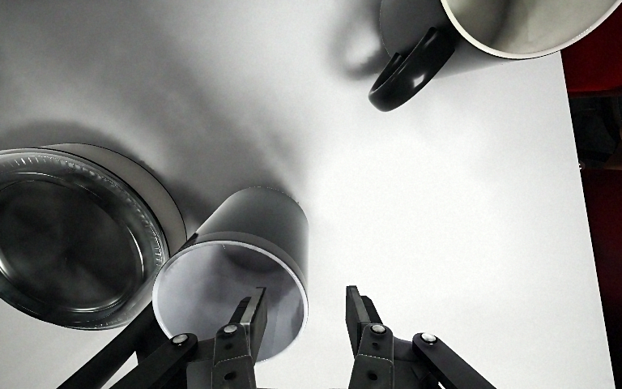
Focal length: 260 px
Q1. Which is farther away in this picture, point (602, 147) or point (213, 289)?
A1. Point (602, 147)

Q2. Can you tell me whether point (488, 383) or point (213, 330) is closer to the camera?
A2. Point (488, 383)

Q3. So how far is point (602, 147) from point (104, 168)? Round it.
A3. 143 centimetres

Q4. Let me know the depth of point (91, 148). Round it.
A4. 20 centimetres

Q5. Depth-wise, which is further back, point (271, 279) or point (104, 168)?
A5. Point (271, 279)

Q6. How far do you reckon point (488, 383) is from point (91, 148)? Round it.
A6. 28 centimetres

